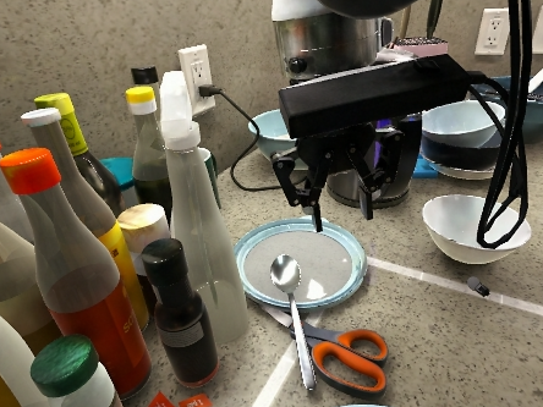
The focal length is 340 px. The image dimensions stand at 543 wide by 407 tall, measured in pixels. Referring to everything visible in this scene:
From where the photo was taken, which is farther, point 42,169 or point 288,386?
point 288,386

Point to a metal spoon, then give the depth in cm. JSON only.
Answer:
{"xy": [279, 269], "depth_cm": 47.1}

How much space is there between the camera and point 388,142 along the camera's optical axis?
357mm

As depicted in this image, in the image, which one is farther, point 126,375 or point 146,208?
point 146,208

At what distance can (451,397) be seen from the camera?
1.049ft

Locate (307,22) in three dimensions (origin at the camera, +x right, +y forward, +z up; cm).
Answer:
(2.8, 26.3, 14.0)

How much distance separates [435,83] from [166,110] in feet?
0.65

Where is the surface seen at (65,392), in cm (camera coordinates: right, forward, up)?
(-14.5, 24.5, -13.3)

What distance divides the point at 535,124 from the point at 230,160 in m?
0.66

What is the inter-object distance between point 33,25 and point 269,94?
1.792ft

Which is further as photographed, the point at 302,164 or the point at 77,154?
the point at 302,164

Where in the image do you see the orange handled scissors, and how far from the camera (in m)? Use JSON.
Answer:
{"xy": [341, 341], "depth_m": 0.363}

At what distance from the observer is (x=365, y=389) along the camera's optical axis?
12.44 inches

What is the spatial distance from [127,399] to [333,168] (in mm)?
308

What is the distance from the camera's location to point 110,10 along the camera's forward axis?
472mm

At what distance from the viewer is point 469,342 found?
367mm

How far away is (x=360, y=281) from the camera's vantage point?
1.425ft

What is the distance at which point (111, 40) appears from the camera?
48.3 centimetres

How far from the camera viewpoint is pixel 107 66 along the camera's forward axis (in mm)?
486
